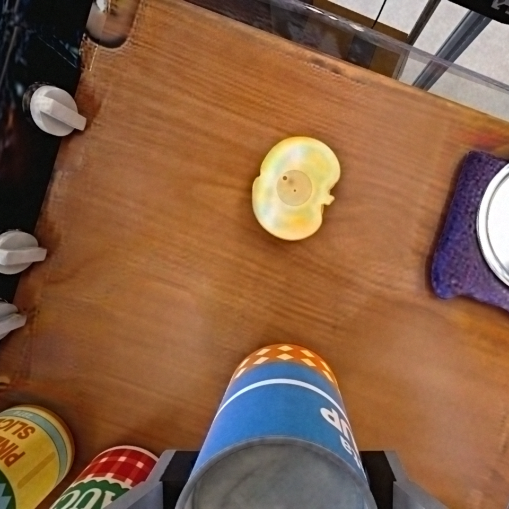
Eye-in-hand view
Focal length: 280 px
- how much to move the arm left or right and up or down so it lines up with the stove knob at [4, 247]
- 16.9 centimetres left, 9.0 centimetres up
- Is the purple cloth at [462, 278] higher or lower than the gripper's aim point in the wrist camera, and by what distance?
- 6.9 centimetres up
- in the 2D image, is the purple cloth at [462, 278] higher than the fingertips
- yes
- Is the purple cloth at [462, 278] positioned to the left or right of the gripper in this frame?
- right
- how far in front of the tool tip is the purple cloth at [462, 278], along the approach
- 7.1 centimetres
